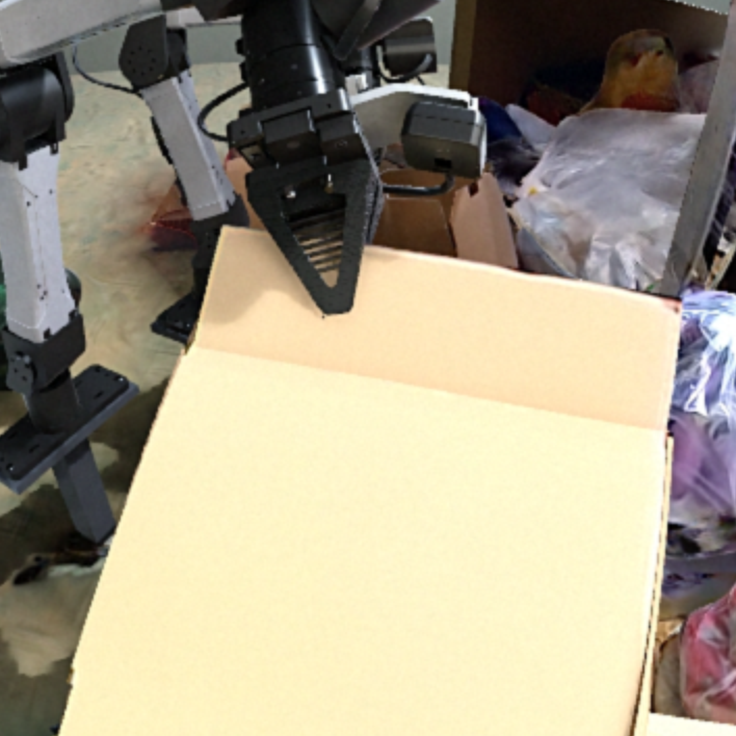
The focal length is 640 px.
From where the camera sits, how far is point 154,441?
0.31 meters

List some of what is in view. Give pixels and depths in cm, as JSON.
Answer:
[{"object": "cardboard box", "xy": [437, 603], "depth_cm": 26.0}]

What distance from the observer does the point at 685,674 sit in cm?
65.0

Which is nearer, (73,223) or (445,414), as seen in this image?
(445,414)

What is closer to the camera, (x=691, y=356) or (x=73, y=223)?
(x=691, y=356)

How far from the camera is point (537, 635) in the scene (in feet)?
0.81

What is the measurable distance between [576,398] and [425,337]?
8.0 cm

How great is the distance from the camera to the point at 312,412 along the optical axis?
1.013 feet

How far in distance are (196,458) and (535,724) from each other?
0.20 metres

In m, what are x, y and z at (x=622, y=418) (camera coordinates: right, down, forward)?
(0.123, 0.025, 0.290)

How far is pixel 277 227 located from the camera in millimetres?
321

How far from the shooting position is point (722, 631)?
24.82 inches

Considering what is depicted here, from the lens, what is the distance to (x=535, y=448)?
0.29 m

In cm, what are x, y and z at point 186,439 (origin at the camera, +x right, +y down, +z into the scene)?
(-9.1, 3.6, 30.8)

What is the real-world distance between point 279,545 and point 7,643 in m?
0.63

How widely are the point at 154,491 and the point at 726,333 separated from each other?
0.69 m

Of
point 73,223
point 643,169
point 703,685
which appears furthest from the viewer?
point 73,223

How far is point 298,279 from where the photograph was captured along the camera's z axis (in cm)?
32.9
